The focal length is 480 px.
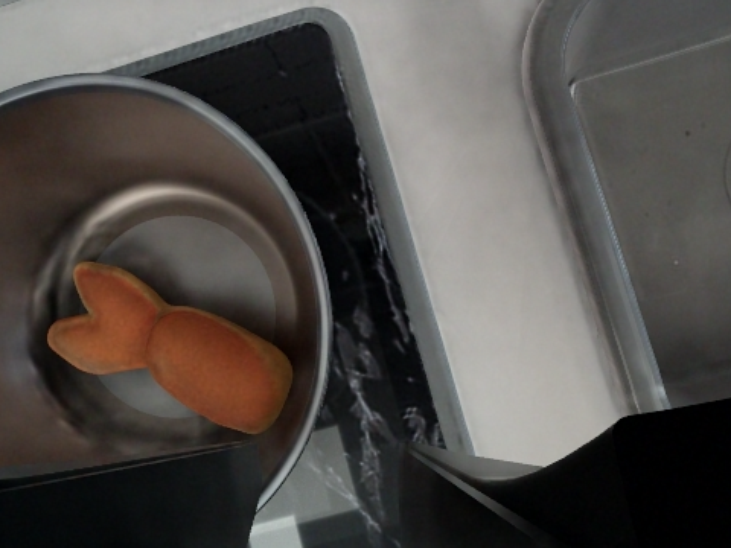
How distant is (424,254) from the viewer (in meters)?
0.161

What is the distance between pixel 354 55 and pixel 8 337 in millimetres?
145

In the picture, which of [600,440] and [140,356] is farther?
[140,356]

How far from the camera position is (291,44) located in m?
0.163

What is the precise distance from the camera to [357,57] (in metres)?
0.162

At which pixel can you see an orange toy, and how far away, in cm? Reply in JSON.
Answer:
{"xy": [102, 341], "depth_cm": 14.8}

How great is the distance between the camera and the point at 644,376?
147 millimetres

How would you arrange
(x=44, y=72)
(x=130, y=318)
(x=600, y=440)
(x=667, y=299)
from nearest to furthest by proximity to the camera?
1. (x=600, y=440)
2. (x=130, y=318)
3. (x=44, y=72)
4. (x=667, y=299)

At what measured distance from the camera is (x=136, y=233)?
16.4 centimetres

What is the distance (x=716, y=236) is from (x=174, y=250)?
228 mm

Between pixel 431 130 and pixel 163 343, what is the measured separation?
0.108 m

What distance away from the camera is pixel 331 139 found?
16.1 cm

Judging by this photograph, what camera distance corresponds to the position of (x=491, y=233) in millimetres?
159

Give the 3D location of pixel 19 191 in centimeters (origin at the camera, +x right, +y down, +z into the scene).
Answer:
(-10.3, -2.5, 14.5)

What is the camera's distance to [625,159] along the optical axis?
0.712ft

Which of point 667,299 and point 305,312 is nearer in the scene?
point 305,312

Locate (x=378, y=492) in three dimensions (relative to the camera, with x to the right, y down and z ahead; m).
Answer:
(0.004, 0.071, 0.155)

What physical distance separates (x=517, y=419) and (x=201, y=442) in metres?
0.104
